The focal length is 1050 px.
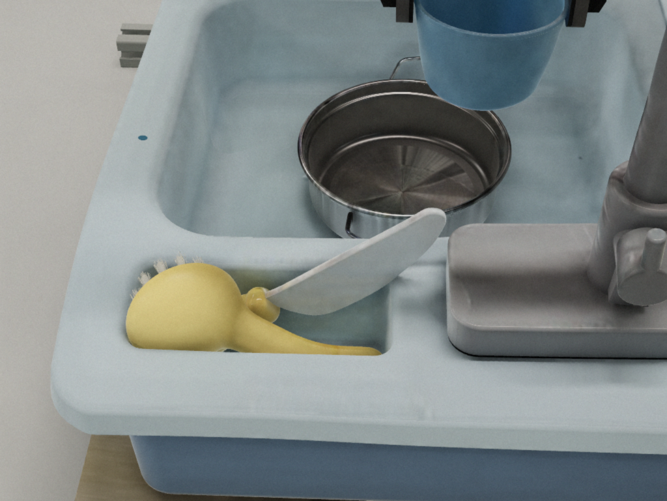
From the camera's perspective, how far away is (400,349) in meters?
0.362

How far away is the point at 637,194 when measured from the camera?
0.328m

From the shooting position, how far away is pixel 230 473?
1.327 ft

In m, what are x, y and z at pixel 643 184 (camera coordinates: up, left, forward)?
(0.020, -0.095, 0.324)

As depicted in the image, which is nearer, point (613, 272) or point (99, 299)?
point (613, 272)

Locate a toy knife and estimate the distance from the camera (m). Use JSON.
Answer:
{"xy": [357, 268], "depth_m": 0.380}

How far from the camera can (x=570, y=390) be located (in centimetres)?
34.9

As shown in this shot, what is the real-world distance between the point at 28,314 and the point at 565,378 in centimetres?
27.3

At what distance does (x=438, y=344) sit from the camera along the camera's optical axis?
36.3 cm

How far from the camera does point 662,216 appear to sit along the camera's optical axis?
0.326 metres

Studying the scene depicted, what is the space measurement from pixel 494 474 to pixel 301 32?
0.828 ft

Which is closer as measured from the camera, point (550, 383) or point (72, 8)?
point (550, 383)

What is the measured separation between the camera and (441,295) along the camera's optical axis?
0.379 m

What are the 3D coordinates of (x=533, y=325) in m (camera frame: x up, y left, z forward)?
(-0.025, -0.066, 0.348)

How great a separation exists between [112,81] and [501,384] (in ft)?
1.223

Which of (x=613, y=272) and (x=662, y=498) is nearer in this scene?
(x=613, y=272)

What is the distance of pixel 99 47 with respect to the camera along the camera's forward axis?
0.661m
